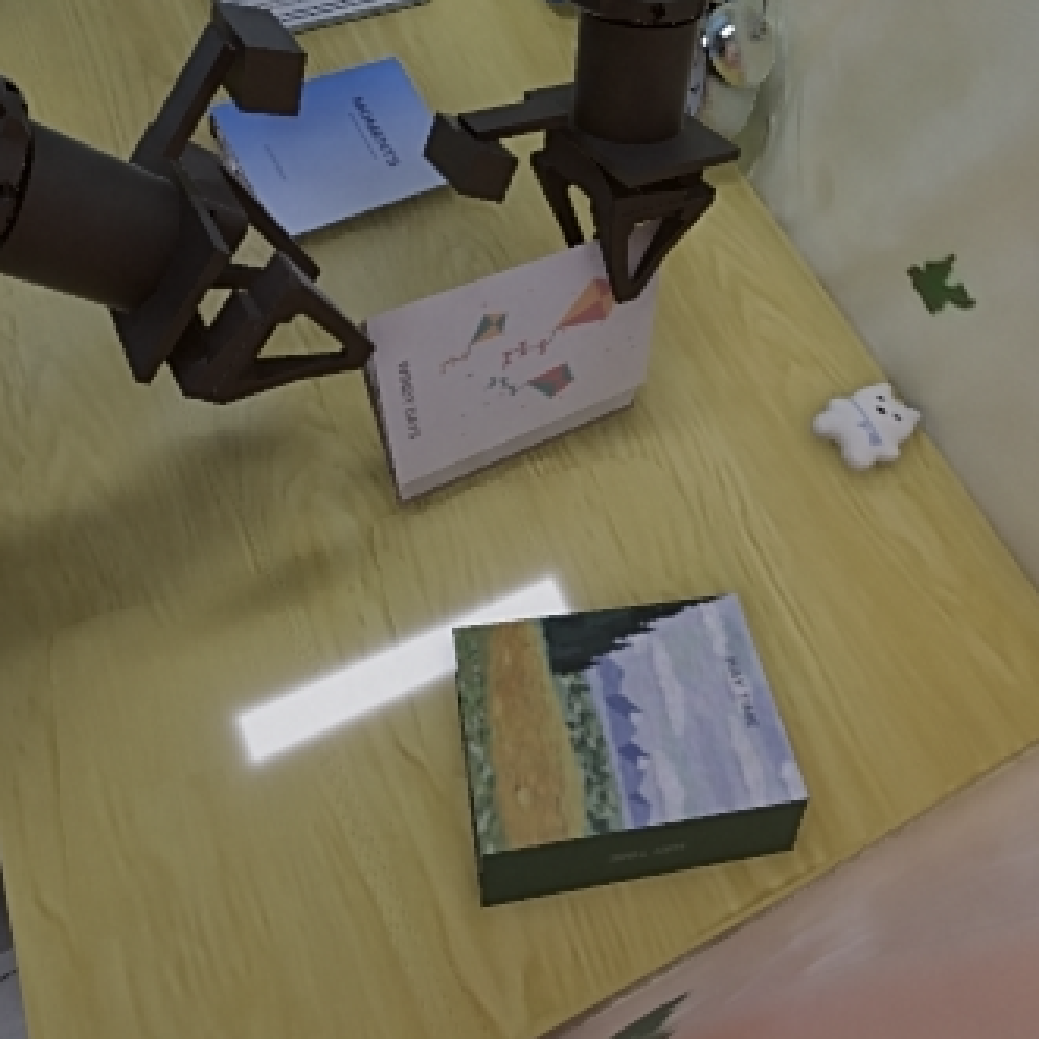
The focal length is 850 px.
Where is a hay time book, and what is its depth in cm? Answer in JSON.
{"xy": [667, 685], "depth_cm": 47.5}
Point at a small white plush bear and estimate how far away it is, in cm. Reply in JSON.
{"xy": [880, 422], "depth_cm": 59.0}
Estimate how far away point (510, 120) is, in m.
0.391
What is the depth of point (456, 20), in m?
0.759
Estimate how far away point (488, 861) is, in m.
0.414
